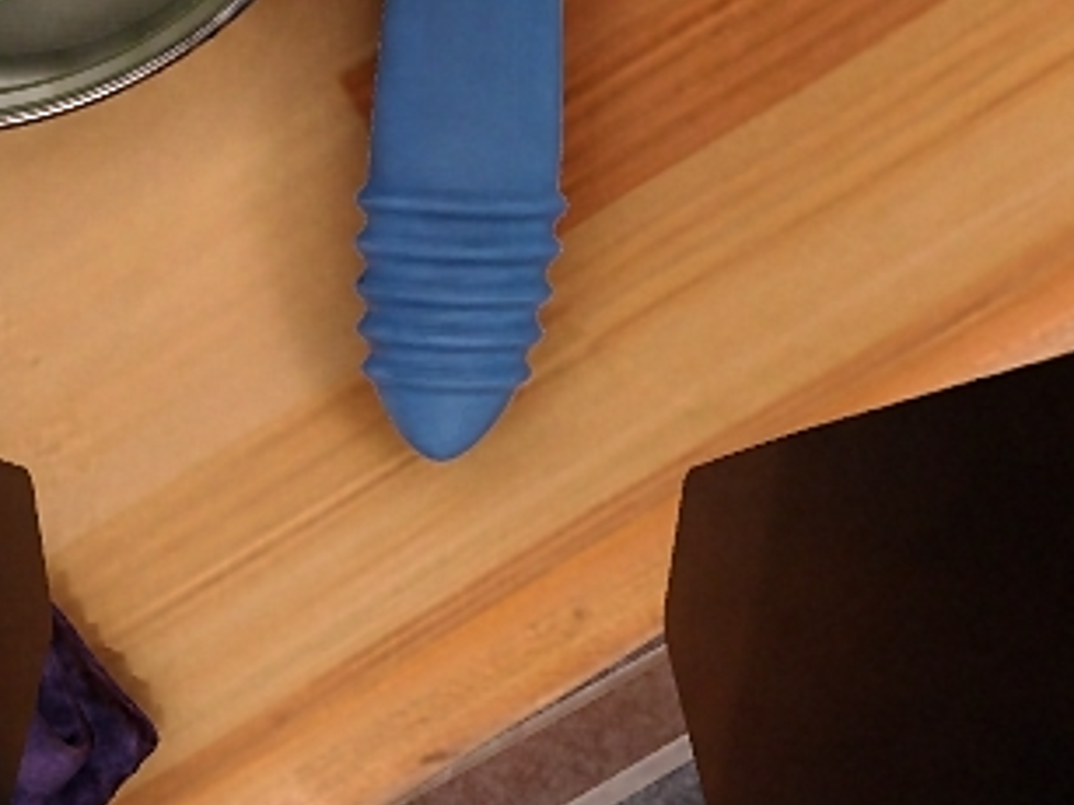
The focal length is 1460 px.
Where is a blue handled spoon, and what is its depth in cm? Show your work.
Location: (463, 285)
Edge pixels: (374, 77), (562, 92)
Size in pixels = √((562 − 374)² + (92 − 77)²) = 189 px
True size ≈ 2.1 cm
Depth = focal length × true size / size in pixels = 1460 × 2.1 / 189 = 16.2 cm
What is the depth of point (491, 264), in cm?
16.3
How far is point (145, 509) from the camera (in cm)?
18.3
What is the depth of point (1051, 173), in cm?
17.5
